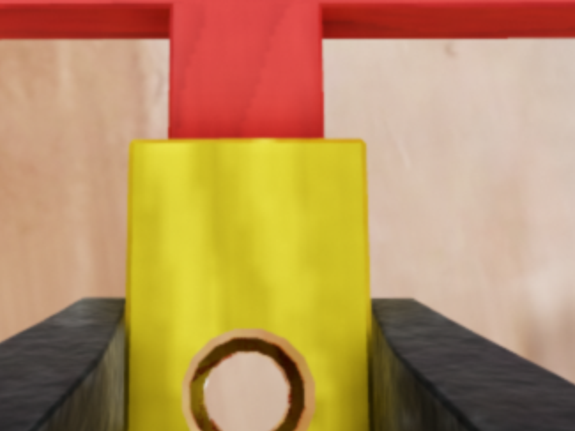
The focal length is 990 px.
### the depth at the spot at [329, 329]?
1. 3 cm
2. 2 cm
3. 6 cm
3

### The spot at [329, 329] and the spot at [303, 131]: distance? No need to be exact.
2 cm

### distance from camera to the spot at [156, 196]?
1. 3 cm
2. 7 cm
2

